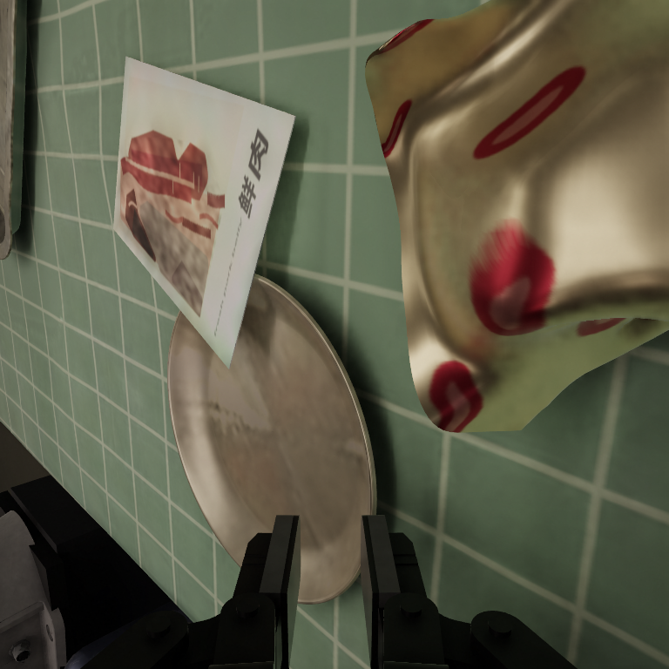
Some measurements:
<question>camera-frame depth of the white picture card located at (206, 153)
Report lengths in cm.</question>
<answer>24.2 cm</answer>
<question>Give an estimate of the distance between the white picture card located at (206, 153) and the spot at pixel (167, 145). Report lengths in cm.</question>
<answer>3.5 cm</answer>
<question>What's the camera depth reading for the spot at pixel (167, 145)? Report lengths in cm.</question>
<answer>26.6 cm</answer>
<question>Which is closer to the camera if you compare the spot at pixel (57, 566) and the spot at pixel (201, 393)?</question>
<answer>The spot at pixel (201, 393)</answer>
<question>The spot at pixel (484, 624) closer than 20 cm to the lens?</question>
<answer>Yes</answer>
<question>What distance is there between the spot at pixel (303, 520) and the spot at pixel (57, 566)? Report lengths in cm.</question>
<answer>40.9 cm</answer>
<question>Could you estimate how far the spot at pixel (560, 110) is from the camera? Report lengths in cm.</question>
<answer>7.7 cm</answer>
